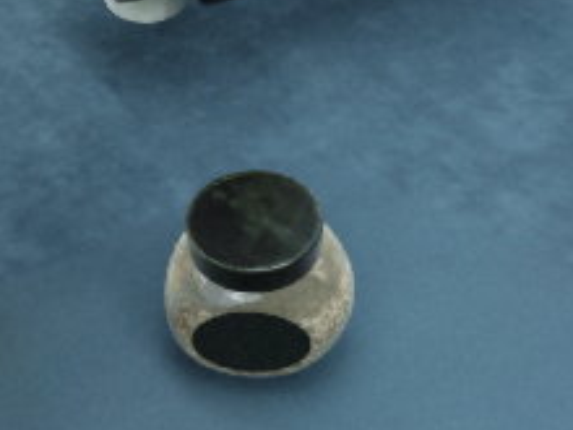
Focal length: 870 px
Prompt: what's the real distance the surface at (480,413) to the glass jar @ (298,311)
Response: 12.4 cm

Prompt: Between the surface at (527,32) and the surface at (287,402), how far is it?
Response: 37.7 cm

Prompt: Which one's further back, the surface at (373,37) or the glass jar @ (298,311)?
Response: The surface at (373,37)

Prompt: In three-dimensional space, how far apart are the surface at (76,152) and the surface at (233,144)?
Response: 9.5 cm

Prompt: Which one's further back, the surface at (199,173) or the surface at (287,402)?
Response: The surface at (199,173)

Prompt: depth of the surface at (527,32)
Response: 68.5 cm

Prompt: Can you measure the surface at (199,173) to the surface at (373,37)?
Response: 18.6 cm

